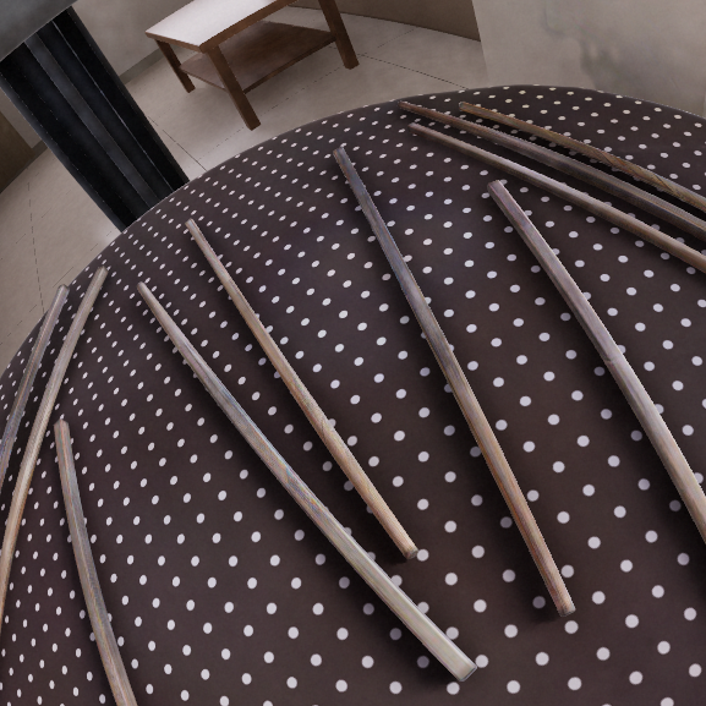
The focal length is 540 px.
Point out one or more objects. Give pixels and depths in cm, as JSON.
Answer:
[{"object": "wooden chopstick", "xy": [59, 299], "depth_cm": 31.3}]

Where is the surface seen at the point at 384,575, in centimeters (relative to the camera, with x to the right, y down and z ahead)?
(0.8, 6.5, 15.0)

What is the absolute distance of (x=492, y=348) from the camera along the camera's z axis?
0.19 metres

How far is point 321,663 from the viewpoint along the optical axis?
147mm

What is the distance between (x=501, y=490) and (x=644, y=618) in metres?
0.06

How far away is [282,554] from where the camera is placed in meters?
0.17

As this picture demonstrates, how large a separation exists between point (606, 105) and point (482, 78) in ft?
5.38

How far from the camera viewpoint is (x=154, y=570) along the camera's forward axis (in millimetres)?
190

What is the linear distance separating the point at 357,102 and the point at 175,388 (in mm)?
1818

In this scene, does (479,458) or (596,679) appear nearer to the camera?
(596,679)

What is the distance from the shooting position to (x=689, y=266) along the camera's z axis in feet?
0.58

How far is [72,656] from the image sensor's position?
0.598ft

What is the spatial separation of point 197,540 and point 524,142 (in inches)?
8.92

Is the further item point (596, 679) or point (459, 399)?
point (459, 399)

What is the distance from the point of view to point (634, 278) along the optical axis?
183 millimetres

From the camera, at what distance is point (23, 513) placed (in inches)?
9.40

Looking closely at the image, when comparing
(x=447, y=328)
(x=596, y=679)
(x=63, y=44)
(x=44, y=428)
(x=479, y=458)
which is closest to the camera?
(x=596, y=679)

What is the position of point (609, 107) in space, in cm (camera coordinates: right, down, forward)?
(12.9, -13.7, 24.6)
